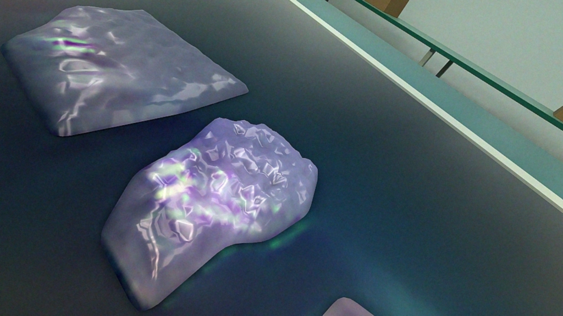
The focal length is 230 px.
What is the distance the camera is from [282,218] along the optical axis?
0.408 ft

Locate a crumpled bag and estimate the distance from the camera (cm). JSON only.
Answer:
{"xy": [217, 169], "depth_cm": 12.2}

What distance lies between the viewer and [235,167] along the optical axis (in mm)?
129

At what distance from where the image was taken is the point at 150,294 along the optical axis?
0.271 feet

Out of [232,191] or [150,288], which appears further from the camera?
[232,191]

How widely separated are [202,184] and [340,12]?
1.01m

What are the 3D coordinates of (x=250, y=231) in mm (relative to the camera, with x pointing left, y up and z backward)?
(16, -37, -115)

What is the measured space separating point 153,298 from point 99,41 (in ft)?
0.58

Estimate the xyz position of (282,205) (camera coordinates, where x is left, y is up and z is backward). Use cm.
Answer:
(-0.1, -2.6, -12.4)

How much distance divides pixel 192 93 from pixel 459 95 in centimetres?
77.2

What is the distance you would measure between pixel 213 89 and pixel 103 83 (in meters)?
0.07

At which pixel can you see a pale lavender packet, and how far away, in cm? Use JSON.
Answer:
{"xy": [138, 73], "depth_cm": 15.4}

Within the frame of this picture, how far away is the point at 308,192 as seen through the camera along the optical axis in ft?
0.47

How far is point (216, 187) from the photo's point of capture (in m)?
0.12

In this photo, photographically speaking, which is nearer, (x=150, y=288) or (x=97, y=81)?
(x=150, y=288)

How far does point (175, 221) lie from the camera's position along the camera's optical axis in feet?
0.31

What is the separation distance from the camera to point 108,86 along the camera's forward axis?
13.6 cm

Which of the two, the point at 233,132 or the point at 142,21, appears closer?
the point at 233,132

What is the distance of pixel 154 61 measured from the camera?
171 mm
